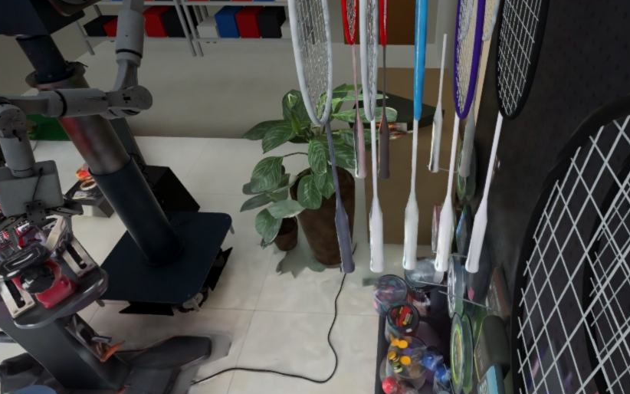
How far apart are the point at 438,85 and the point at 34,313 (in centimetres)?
192.6

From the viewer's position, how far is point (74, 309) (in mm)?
1297

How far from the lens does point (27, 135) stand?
0.798 metres

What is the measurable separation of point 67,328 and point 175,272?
1.666 feet

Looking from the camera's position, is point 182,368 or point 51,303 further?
point 182,368

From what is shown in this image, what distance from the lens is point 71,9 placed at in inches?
45.64

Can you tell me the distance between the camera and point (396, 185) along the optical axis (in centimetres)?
187.1

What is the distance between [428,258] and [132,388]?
1.346m

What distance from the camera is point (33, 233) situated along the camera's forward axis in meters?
1.172

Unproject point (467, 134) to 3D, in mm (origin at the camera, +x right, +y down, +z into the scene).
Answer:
(417, -168, 957)

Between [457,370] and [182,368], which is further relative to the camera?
[182,368]

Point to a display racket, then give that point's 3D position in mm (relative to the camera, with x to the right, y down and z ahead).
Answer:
[422, 8], at (121, -208, 391)

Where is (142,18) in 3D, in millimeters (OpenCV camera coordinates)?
(-436, -473, 1063)

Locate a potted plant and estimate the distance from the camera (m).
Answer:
[321,210], 1.790 m

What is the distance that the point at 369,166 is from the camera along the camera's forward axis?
5.960 ft

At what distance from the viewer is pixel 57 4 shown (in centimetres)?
113.4

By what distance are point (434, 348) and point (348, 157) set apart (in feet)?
2.749

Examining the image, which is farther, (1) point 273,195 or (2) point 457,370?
(1) point 273,195

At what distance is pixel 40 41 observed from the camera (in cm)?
130.6
